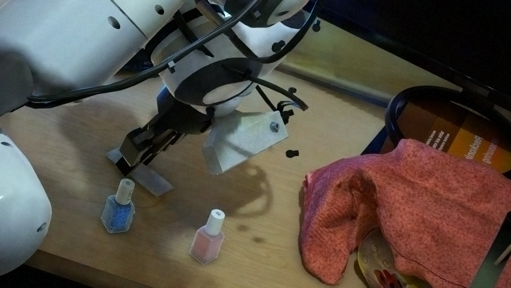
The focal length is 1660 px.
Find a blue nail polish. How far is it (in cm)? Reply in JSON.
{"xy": [114, 215], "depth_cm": 199.2}
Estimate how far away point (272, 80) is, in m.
2.378
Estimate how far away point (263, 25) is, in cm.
146.8
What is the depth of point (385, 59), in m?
2.496
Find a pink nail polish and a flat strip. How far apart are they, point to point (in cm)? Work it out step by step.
Pink nail polish: pixel (201, 244), depth: about 200.2 cm
Flat strip: pixel (151, 185), depth: about 209.4 cm
Gap in the image plane: about 9.5 cm
Depth gap = 209.4 - 200.2 = 9.2 cm
Straight-line distance = sqrt(gap in the image plane^2 + depth gap^2) = sqrt(9.5^2 + 9.2^2) = 13.2 cm
